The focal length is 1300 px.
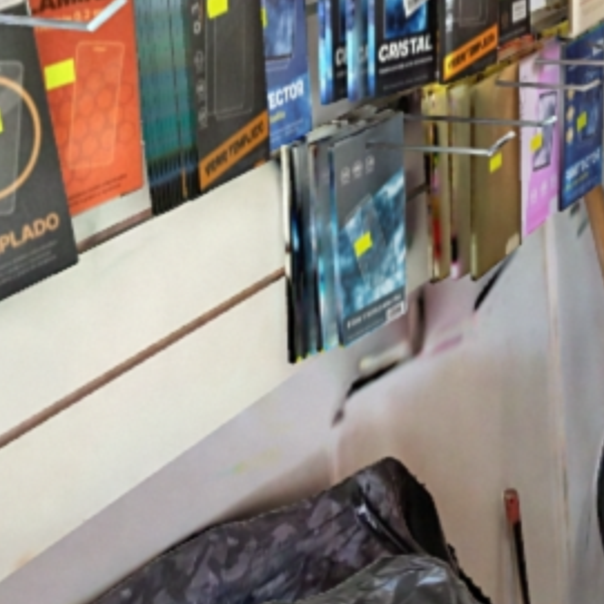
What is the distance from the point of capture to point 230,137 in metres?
0.85

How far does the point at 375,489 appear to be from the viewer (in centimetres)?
119.5

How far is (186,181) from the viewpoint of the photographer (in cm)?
83.7

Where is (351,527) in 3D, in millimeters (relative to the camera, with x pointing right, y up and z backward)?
(45, -202, -1186)

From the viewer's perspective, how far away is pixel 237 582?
3.700 feet

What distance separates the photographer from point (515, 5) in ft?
3.65

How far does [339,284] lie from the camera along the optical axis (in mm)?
1022

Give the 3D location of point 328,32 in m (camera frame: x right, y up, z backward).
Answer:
(0.020, 0.199, -0.952)

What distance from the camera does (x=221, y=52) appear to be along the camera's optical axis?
825mm

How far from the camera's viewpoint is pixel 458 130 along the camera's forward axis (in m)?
1.12
